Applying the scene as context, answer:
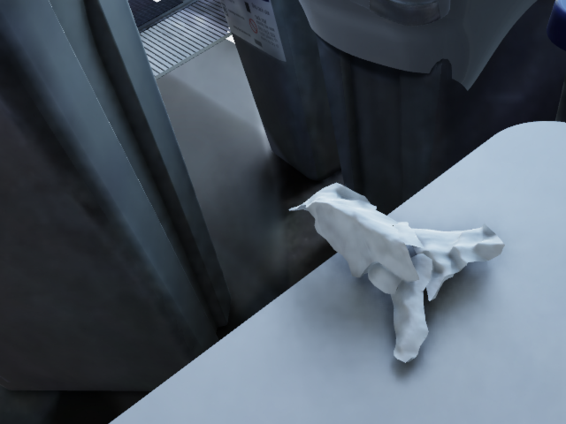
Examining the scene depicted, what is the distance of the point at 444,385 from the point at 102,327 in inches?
23.24

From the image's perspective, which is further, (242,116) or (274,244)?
(242,116)

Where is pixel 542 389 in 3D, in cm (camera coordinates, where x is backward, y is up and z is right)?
(-20.9, -7.2, 10.5)

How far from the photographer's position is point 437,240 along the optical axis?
24.3 centimetres

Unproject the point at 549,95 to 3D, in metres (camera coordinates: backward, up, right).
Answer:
(-0.808, 0.182, 0.418)

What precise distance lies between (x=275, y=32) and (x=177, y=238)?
0.392 m

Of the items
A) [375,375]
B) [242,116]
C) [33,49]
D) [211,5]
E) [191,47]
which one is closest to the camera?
[375,375]

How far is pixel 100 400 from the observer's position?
90.7cm

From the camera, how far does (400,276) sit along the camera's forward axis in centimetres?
23.3

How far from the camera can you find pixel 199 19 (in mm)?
1772

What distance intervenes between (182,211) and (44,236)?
0.723 feet

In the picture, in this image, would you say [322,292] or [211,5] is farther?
[211,5]

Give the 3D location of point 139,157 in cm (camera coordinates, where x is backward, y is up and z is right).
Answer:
(-63.5, 6.7, -17.7)

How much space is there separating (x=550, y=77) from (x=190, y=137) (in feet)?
2.856

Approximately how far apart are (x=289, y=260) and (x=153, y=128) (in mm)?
488

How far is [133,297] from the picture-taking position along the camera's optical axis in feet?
2.086

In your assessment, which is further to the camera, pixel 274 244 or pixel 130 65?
pixel 274 244

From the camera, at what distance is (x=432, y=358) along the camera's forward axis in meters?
0.225

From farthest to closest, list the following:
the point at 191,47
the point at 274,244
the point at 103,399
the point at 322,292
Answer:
the point at 191,47 → the point at 274,244 → the point at 103,399 → the point at 322,292

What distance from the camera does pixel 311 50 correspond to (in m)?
0.910

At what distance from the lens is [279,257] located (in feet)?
3.451

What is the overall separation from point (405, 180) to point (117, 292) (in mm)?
447

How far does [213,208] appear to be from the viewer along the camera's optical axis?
117.1cm
